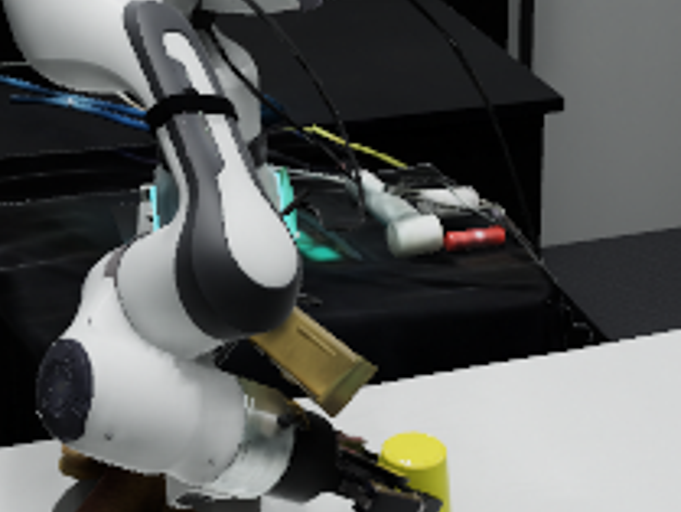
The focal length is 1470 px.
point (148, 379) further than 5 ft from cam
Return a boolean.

False

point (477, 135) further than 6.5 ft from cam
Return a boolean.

True

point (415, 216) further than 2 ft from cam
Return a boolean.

True

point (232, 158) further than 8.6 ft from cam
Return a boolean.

False

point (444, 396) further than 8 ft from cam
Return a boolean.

False

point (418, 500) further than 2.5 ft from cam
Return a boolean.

True

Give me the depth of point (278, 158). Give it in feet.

Point (278, 158) sits 7.1 ft from the camera.

